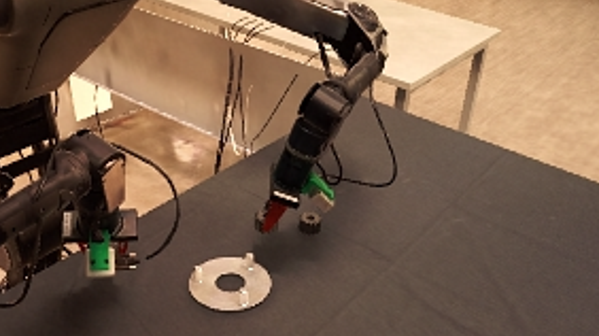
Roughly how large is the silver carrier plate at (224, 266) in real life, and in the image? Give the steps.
Actual size ≈ 13.6 cm
Edge pixels: (189, 291), (269, 279)
Apparent size = sqrt((269 - 189)^2 + (291 - 279)^2) = 81 px
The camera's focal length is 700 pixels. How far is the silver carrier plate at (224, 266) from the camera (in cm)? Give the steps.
Depth = focal length * actual size / apparent size = 700 * 13.6 / 81 = 117.5 cm
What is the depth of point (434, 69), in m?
2.415
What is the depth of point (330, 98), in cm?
108.0
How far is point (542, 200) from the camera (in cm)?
147.9
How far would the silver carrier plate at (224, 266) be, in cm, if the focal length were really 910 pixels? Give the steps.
Depth = focal length * actual size / apparent size = 910 * 13.6 / 81 = 152.8 cm
